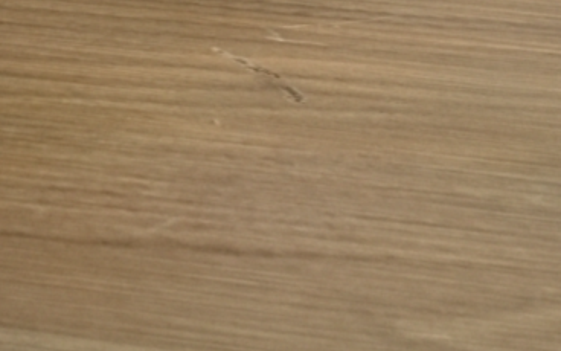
How far do you reckon pixel (x=537, y=110) is from pixel (x=246, y=150)? Report lengths in mm. Reply in plain English.
They're about 84 mm apart.
What depth would a depth sensor at the camera report for pixel (x=537, y=110)? Report lengths in mm. Reply in plain English.
447 mm or so.
What's the distance to pixel (x=54, y=8) from the camera position? Report lengths in mm. Reply in plain English.
I'd estimate 492 mm.
Work out how far pixel (x=105, y=45) is from the camera's viewpoint. Report lengths in mm. Reply in plain English.
475 mm, roughly.
Camera distance of pixel (x=330, y=37)? Report lengths in mm. Reply in plain English.
The depth is 477 mm.
What is the distance between the camera and pixel (x=269, y=25)? Report lengths in mm. Reply in plain English.
I'd say 483 mm.
Camera distance of pixel (x=246, y=150)? Report lengths in mm. Reply in plain English.
It's roughly 434 mm from the lens.
